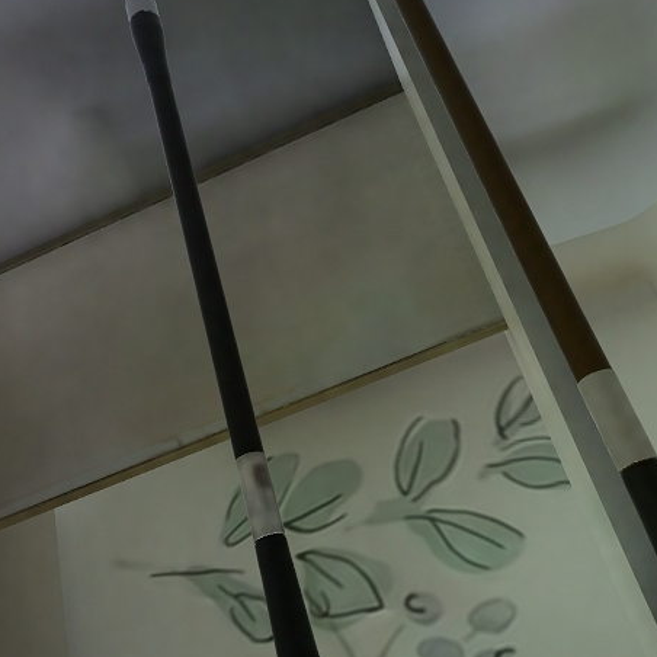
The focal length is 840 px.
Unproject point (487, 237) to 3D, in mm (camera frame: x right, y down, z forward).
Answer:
(44, -25, 233)

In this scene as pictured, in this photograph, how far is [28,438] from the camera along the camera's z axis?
1.348 ft

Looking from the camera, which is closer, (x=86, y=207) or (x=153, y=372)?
(x=153, y=372)

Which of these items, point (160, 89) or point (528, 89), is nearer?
point (160, 89)

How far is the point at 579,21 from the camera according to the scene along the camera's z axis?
16.92 inches

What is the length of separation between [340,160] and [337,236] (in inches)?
1.74

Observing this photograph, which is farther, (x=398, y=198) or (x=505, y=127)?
(x=505, y=127)

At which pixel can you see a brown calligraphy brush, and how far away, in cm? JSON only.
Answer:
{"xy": [525, 237], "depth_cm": 19.1}

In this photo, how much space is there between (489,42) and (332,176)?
4.19 inches

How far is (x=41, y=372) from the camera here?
1.395 feet

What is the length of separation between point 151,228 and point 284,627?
30.5cm

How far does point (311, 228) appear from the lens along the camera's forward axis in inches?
16.07

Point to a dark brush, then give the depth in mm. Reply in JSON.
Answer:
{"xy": [151, 45], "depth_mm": 259}

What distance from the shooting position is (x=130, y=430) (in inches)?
15.49

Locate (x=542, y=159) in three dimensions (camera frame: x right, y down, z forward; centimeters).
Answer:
(13.3, -10.5, 52.0)

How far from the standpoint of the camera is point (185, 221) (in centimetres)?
22.6

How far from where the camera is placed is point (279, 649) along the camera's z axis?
0.559ft

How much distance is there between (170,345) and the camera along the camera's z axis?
40.6cm

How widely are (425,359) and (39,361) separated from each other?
0.200 meters
